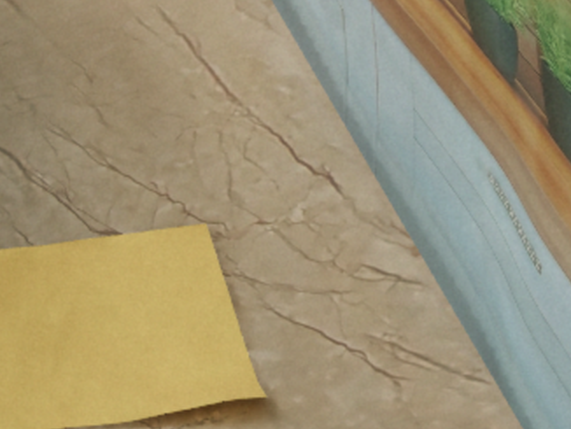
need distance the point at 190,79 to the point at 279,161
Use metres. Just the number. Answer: 0.10
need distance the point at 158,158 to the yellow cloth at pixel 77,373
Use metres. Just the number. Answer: 0.18
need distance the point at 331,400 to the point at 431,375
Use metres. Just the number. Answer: 0.06
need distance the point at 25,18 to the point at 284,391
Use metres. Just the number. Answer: 0.36
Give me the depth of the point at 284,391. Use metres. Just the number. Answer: 1.30
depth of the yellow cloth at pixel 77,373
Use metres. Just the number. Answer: 1.30
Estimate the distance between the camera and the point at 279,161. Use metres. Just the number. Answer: 1.42
